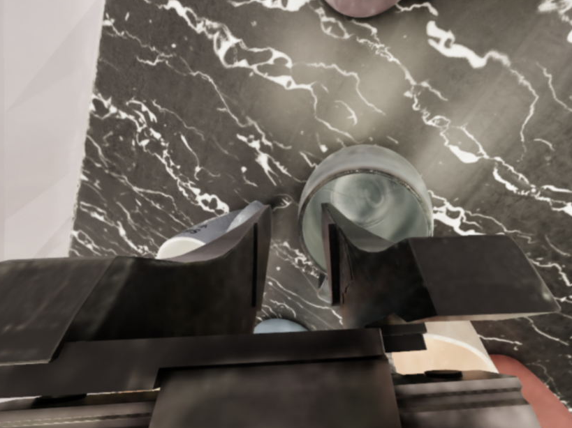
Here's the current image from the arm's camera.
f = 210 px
Estimate the left/right move needed to align the gripper with pixel (277,174). Use a full sentence.
Answer: The lateral offset of pixel (277,174) from the gripper fingertips is 0.026 m left.
From the wrist camera view, how far is pixel (441,40) from the fingertips? Use a full sentence.
Answer: Distance from the claw tips to pixel (441,40) is estimated at 0.163 m.
Forward gap along the tool axis between gripper tips and pixel (277,174)? Use a full sentence.
Answer: To be level with pixel (277,174), the gripper must still advance 0.065 m.
